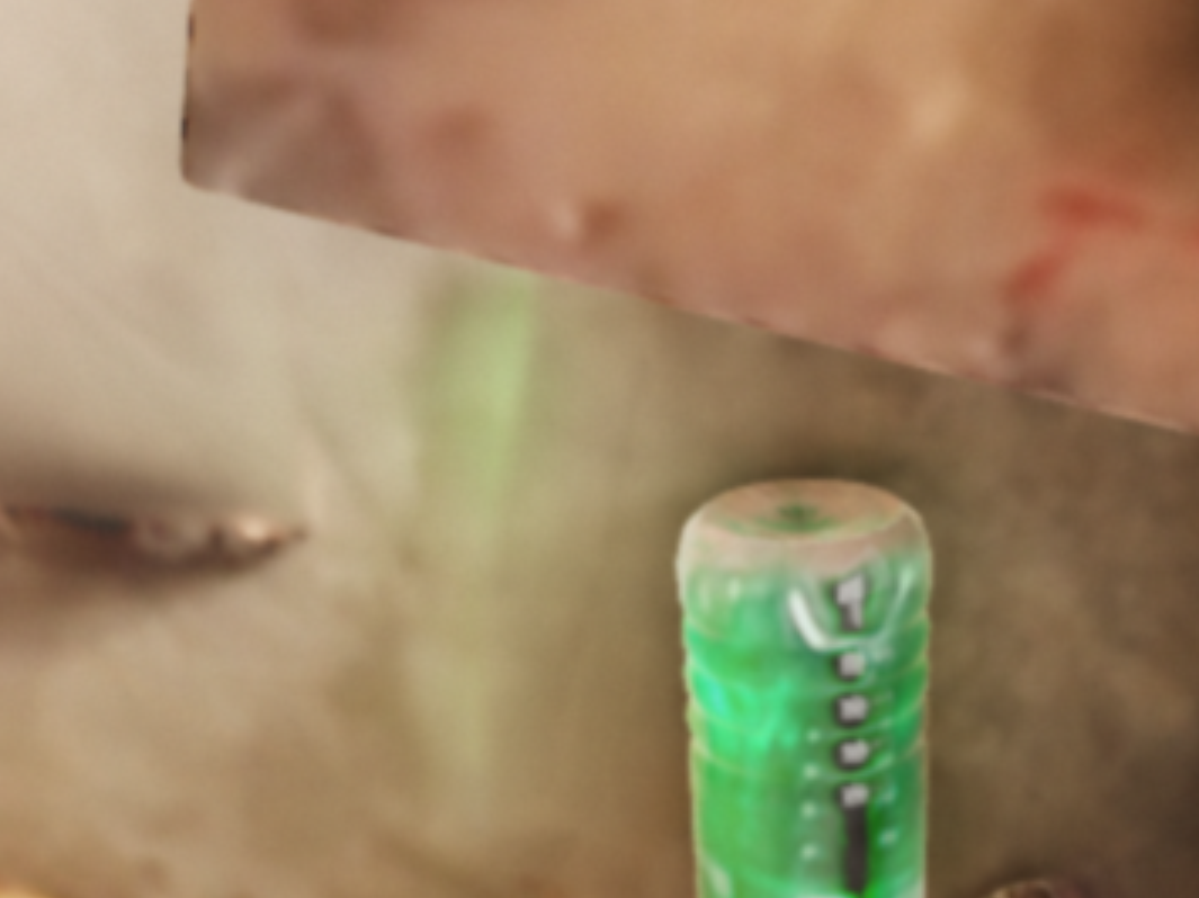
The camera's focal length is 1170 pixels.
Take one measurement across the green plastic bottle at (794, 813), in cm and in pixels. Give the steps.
True size ≈ 5.0 cm
Endpoints: (693, 813), (924, 813)
Size in the image = 924 - 693 = 231 px
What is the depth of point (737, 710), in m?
0.24
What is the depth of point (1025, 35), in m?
0.17
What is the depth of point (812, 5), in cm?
16.7
